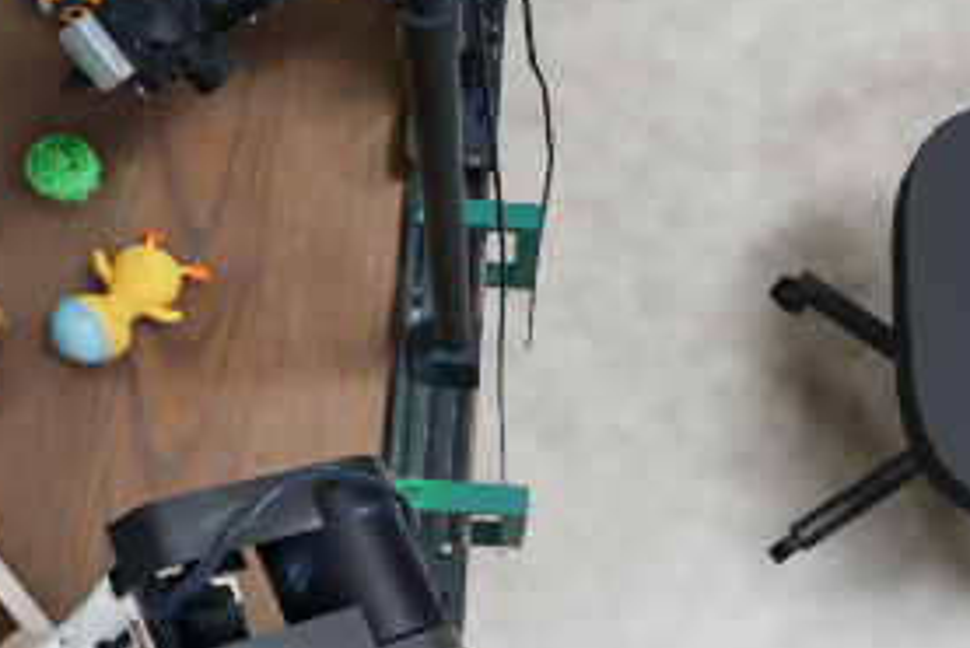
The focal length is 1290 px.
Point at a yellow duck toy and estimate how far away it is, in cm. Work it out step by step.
Location: (138, 267)
Edges: (79, 360), (164, 252)
Size in pixels = √((164 − 79)² + (360 − 252)²) = 137 px
True size ≈ 10.0 cm
Depth = focal length × true size ÷ size in pixels = 1290 × 10.0 ÷ 137 = 94.2 cm
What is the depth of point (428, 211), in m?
0.73
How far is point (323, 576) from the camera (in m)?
0.51
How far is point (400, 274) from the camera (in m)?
1.02
